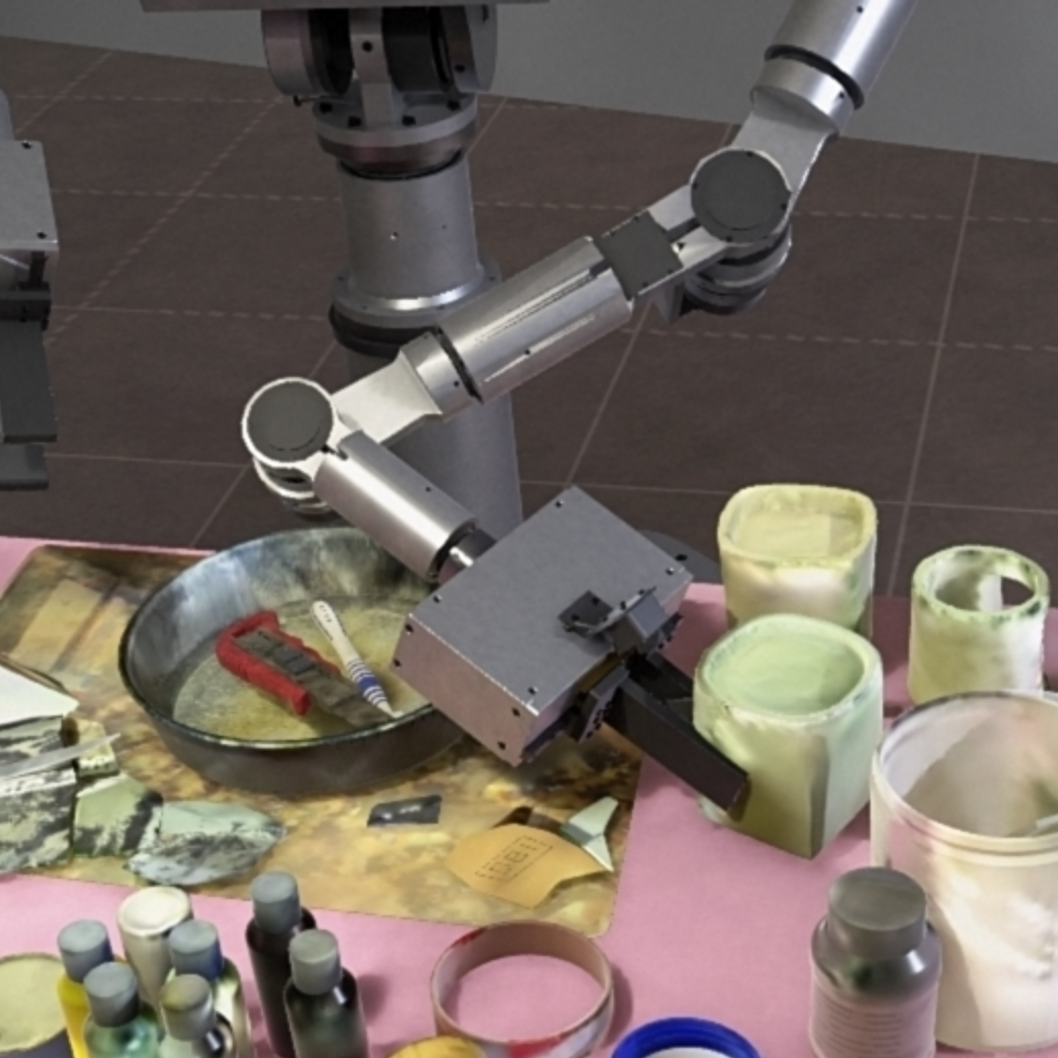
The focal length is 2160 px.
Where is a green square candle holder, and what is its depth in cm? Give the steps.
Position in the image: (808, 732)
Edges: (787, 614), (787, 851)
Apparent size = 851 - 614 = 237 px
True size ≈ 12.0 cm
Depth = focal length × true size / apparent size = 2160 × 12.0 / 237 = 109.4 cm
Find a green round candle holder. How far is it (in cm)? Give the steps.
Position in the image: (950, 618)
Edges: (911, 625), (1043, 625)
Apparent size = 1043 - 911 = 132 px
True size ≈ 7.1 cm
Depth = focal length × true size / apparent size = 2160 × 7.1 / 132 = 116.2 cm
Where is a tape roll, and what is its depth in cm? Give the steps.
Position in the image: (508, 936)
Edges: (430, 998), (613, 998)
Apparent size = 613 - 430 = 183 px
True size ≈ 8.4 cm
Depth = focal length × true size / apparent size = 2160 × 8.4 / 183 = 99.1 cm
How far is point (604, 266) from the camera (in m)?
1.192
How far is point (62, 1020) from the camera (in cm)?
98.1
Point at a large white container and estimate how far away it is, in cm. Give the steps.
Position in the image: (1038, 963)
Edges: (998, 691), (998, 1053)
Apparent size = 1053 - 691 = 362 px
True size ≈ 16.2 cm
Depth = focal length × true size / apparent size = 2160 × 16.2 / 362 = 96.7 cm
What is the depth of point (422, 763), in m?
1.159
